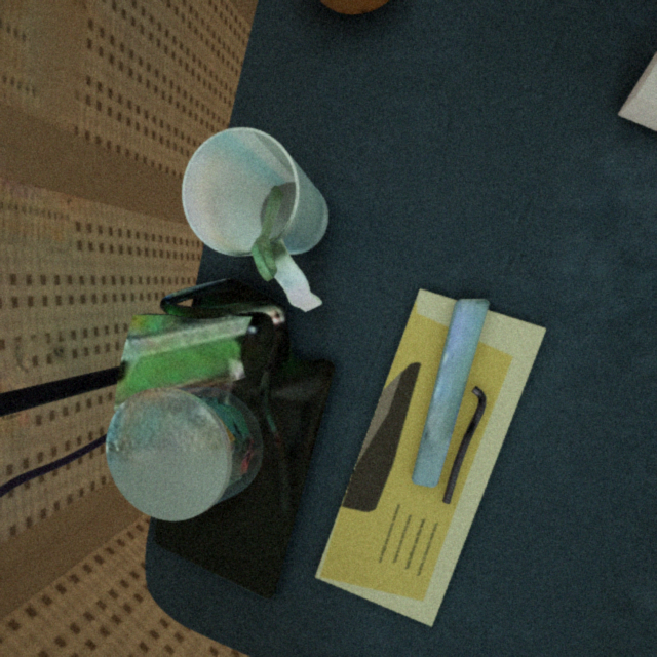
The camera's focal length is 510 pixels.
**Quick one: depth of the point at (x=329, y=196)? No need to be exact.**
40 centimetres

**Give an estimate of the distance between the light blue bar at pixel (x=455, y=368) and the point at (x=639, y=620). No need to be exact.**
23 centimetres

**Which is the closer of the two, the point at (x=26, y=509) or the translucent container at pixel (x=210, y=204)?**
The translucent container at pixel (x=210, y=204)

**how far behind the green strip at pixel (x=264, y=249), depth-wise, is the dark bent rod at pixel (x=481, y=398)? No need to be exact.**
8 centimetres

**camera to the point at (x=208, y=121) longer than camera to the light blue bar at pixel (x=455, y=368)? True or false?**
True

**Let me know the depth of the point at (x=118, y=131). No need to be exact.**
65 centimetres

